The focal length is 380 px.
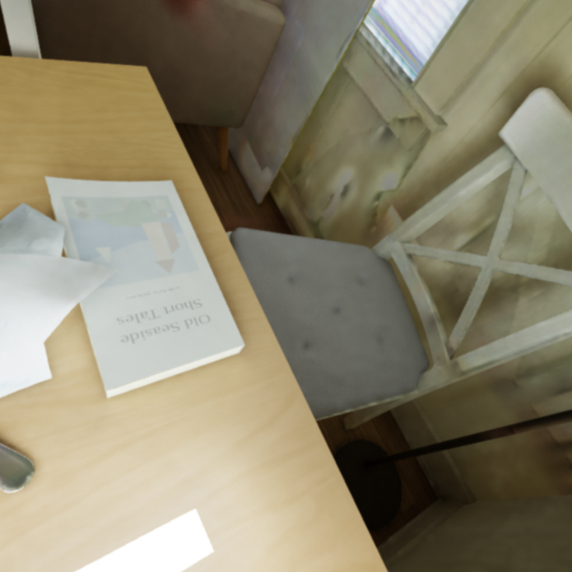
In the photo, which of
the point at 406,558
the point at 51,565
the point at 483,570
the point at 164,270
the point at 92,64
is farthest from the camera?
the point at 406,558

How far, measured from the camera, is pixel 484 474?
1067 mm

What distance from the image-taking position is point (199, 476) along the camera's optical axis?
315 mm

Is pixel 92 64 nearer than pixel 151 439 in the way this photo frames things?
No

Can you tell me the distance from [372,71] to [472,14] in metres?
0.290

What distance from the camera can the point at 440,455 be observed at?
3.800 ft

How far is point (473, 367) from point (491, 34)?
0.688m

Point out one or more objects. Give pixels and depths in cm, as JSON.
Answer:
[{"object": "chair", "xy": [366, 337], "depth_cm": 78.6}, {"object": "floor lamp", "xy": [381, 495], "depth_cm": 110.1}, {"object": "paperback", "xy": [159, 267], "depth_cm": 37.4}]

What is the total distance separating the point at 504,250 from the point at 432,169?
0.912 ft

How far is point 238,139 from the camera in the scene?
5.225 ft

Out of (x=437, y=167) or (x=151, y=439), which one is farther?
(x=437, y=167)

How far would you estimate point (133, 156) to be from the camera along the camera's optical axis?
46.7 centimetres

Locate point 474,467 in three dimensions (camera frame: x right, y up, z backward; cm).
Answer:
(54.0, -52.4, -108.9)

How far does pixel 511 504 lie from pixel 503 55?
1068 millimetres

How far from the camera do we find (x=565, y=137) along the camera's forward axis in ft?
2.129

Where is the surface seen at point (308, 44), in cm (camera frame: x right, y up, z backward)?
(6.9, 75.4, -118.8)

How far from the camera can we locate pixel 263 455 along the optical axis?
343mm

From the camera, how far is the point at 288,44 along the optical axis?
1.257 metres
